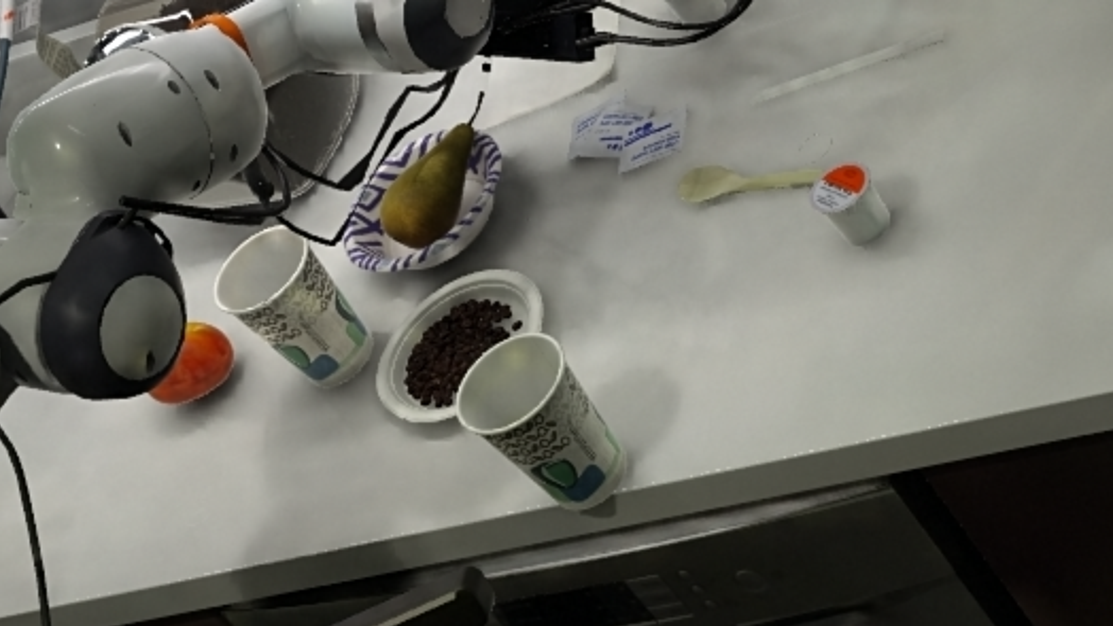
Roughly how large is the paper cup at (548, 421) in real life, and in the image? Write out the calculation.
Physical span ≈ 13.5 cm
Endpoints: (482, 355), (615, 488)
Span in pixels = √((615 - 482)² + (488 - 355)²) = 188 px
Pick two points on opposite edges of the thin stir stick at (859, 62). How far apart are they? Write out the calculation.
Physical span ≈ 16.4 cm
Endpoints: (751, 100), (942, 34)
Span in pixels = √((942 - 751)² + (100 - 34)²) = 202 px
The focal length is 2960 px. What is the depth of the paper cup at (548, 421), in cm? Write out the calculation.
Distance from the camera = focal length · physical span / span in pixels = 2960 · 13.5 / 188 = 212.6 cm
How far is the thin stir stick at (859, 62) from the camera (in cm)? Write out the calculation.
Distance from the camera = focal length · physical span / span in pixels = 2960 · 16.4 / 202 = 240.3 cm
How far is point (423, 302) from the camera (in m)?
2.358
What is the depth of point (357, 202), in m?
2.353
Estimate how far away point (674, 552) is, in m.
2.162
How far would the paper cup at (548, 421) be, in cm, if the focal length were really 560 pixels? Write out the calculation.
Distance from the camera = focal length · physical span / span in pixels = 560 · 13.5 / 188 = 40.2 cm
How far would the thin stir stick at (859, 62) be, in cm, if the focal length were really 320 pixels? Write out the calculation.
Distance from the camera = focal length · physical span / span in pixels = 320 · 16.4 / 202 = 26.0 cm
